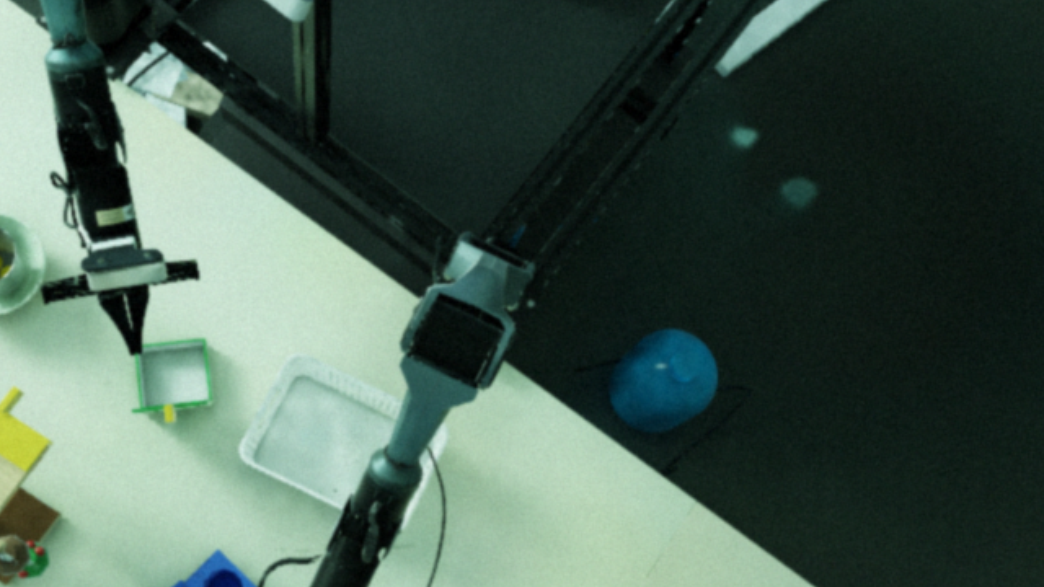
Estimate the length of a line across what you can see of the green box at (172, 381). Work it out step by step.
Physical size ≈ 8.5 cm
Edges: (138, 385), (210, 377)
Apparent size = √((210 - 138)² + (385 - 377)²) = 72 px
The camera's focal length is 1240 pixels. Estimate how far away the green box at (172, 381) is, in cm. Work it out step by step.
Depth = focal length · physical size / apparent size = 1240 · 8.5 / 72 = 146.4 cm
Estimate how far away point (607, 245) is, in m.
2.472
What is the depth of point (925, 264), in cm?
258.3
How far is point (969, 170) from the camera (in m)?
2.643
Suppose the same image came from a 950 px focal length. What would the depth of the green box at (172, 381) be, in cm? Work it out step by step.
Depth = focal length · physical size / apparent size = 950 · 8.5 / 72 = 112.2 cm
